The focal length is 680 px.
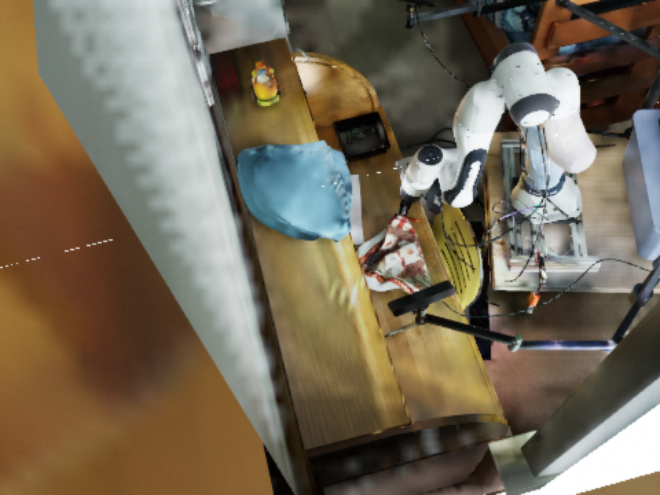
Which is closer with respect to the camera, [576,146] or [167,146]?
[167,146]

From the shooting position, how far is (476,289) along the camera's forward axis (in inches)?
83.57

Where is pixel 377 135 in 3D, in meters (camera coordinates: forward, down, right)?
(2.456, -0.406, 0.171)

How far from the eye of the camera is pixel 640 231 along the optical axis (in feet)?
7.039

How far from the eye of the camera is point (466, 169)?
1854mm

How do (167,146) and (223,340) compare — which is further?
(223,340)

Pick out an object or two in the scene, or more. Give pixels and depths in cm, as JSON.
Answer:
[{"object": "black tray", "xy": [373, 150], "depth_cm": 236.8}, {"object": "light blue cloth", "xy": [285, 175], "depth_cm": 176.9}]

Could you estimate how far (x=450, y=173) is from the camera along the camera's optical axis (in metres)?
1.974

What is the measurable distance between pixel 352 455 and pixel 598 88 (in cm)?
222.3

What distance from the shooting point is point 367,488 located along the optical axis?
2179mm

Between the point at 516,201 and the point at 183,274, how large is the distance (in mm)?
1757

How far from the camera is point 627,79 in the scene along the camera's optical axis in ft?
10.132

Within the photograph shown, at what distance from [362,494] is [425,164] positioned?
1113mm

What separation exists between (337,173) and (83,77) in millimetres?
1409

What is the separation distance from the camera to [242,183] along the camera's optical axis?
1849 millimetres

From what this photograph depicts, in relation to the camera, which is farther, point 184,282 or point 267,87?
point 267,87

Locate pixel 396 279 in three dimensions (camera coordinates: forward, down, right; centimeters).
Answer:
(210.6, 10.0, 20.6)

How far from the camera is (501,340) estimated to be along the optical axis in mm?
1769
